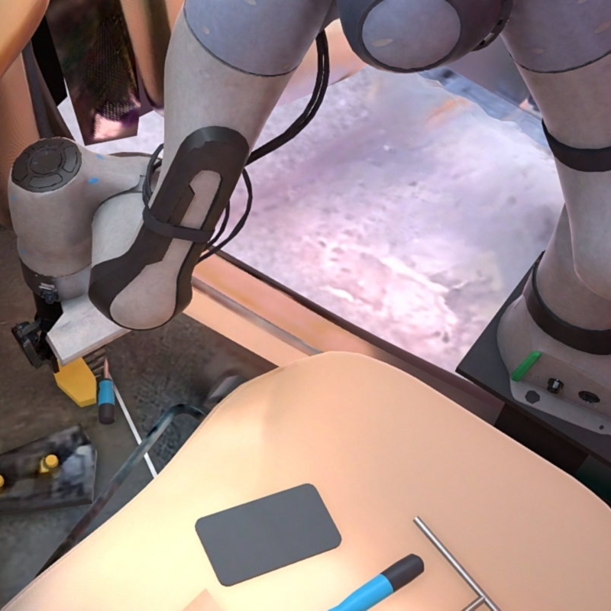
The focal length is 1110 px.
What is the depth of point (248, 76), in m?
0.895
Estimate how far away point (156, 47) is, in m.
1.413
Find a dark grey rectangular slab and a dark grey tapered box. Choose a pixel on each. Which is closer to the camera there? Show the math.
Dark grey rectangular slab: at (247, 544), depth ≈ 99.8 cm
Dark grey tapered box: at (33, 480), depth ≈ 130.0 cm
Compare the depths: 99.8 < 130.0
Answer: dark grey rectangular slab
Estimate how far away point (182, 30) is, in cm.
90.7
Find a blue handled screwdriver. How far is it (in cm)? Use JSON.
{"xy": [387, 581], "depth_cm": 96.8}
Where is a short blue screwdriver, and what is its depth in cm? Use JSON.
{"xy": [107, 406], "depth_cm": 134.7}
